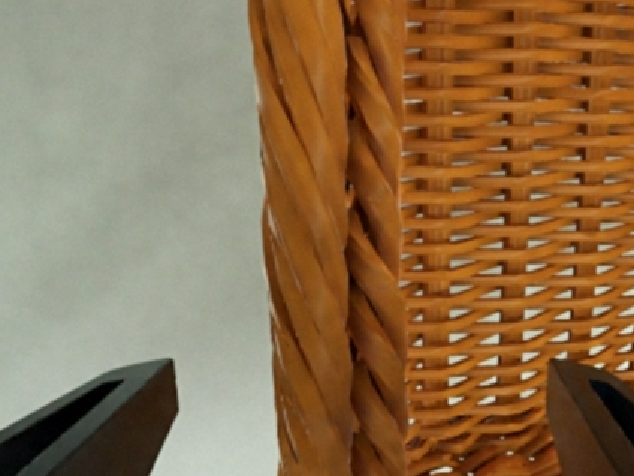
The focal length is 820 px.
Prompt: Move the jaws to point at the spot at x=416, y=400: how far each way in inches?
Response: 0.3 inches right, 1.5 inches down

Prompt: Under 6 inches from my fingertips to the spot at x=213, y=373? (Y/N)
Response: N

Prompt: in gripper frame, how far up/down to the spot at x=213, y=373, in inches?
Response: 3.0 inches down

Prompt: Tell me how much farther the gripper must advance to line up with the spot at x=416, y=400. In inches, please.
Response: 3.0 inches

